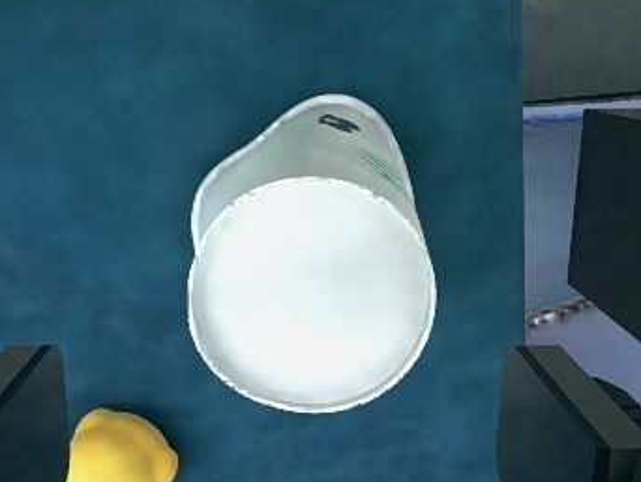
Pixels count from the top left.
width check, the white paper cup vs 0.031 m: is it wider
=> yes
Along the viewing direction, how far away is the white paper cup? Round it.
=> 0.18 m or so.
